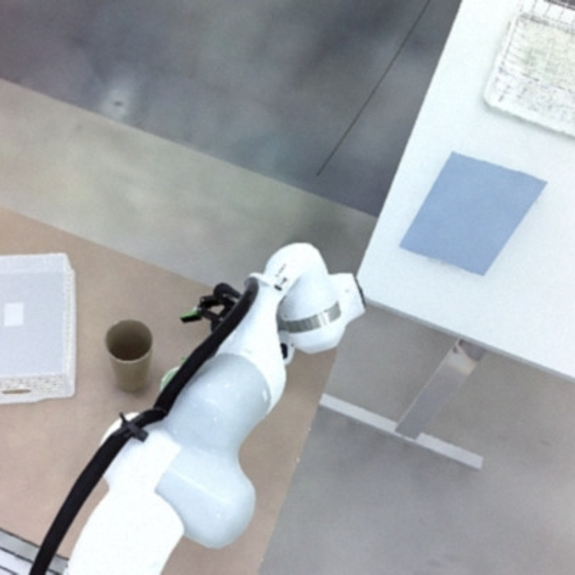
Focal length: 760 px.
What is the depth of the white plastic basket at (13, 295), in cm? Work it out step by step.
True size ~ 29.2 cm
Opposite edges: (16, 254), (16, 402)
Size in the image = 402 - 254 = 148 px
Distance from the camera = focal length * true size / size in the image = 760 * 29.2 / 148 = 149.9 cm
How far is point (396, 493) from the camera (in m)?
2.313
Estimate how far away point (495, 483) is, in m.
2.353
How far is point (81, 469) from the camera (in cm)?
137.1
